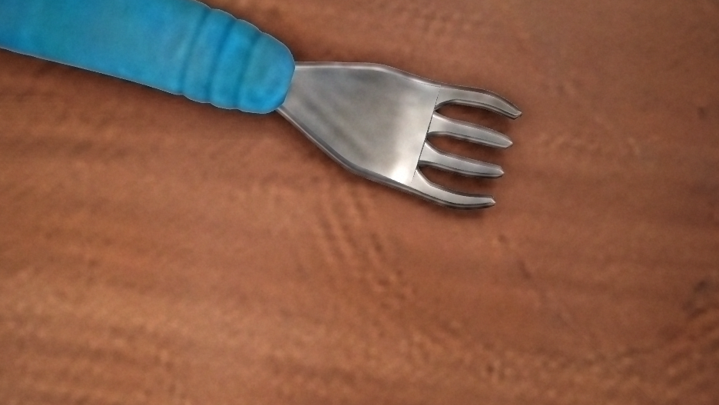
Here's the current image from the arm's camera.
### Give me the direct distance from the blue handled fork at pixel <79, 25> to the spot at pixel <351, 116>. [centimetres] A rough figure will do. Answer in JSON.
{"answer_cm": 6}

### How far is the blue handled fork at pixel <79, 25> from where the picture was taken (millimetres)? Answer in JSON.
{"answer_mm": 170}

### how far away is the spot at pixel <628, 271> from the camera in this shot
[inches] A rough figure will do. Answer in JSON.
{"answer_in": 7}

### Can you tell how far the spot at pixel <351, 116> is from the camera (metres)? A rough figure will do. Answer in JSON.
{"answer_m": 0.18}

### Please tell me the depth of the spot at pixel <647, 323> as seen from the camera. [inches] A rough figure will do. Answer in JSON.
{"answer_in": 7}

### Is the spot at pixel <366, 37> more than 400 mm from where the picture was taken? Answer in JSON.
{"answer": false}

